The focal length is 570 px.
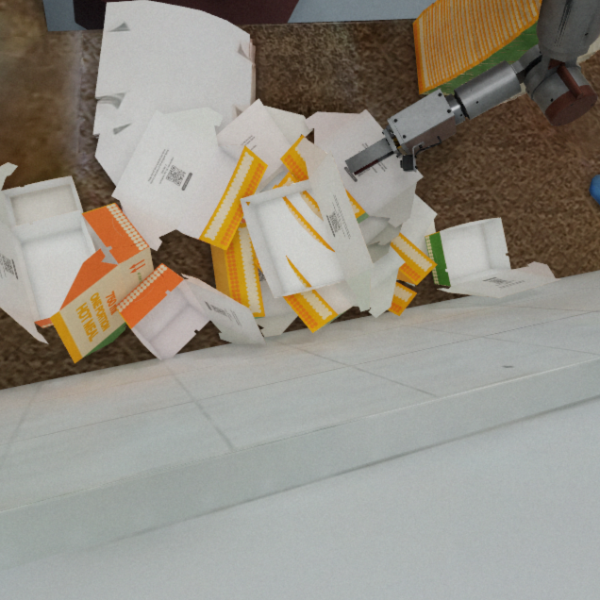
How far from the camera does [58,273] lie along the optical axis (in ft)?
3.042

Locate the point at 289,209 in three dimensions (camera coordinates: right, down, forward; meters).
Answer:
(-0.019, -0.150, 0.928)

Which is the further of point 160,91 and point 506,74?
point 160,91

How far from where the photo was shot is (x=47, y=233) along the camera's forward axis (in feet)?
3.070

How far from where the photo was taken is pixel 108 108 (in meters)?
0.964

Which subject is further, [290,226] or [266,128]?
[266,128]

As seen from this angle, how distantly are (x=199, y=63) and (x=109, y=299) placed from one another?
1.561ft

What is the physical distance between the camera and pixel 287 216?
0.930m

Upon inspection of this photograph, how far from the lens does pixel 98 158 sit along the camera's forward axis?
96.8cm

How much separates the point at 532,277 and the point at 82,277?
862mm

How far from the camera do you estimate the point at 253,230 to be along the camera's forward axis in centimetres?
90.6

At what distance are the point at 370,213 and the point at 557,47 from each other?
1.346ft

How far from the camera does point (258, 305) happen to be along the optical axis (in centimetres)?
97.4

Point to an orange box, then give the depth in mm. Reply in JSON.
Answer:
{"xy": [162, 304], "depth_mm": 990}

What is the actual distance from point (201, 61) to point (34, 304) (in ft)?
1.733

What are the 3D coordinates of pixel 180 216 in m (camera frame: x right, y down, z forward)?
(-0.209, -0.147, 0.969)

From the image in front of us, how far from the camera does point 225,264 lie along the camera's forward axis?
97.0 cm

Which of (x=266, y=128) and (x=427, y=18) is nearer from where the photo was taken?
(x=266, y=128)
